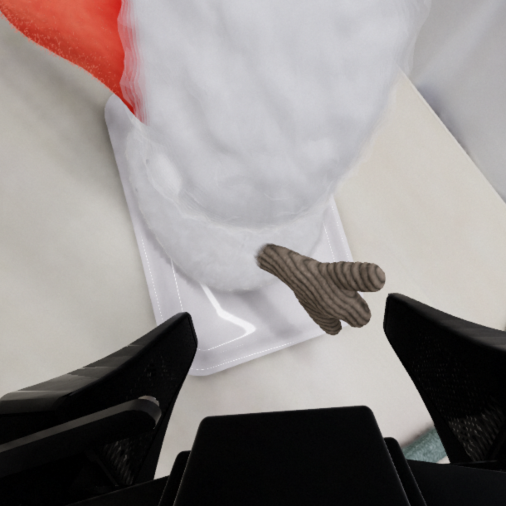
- fingertips to the surface at (x=34, y=288) (centimeters): 20.0
- horizontal and vertical gripper correction for the surface at (x=43, y=216) (centimeters; count right and up as positive): (-19.2, 3.9)
- the surface at (x=391, y=175) left or right of hand: right
- fingertip plane to the surface at (x=43, y=216) (centimeters): 9.2
- up-down alignment to the surface at (x=391, y=175), tool frame (centimeters; use signs: + is up): 6.8
- fingertip approach offset of the surface at (x=391, y=175) (centimeters): 23.5
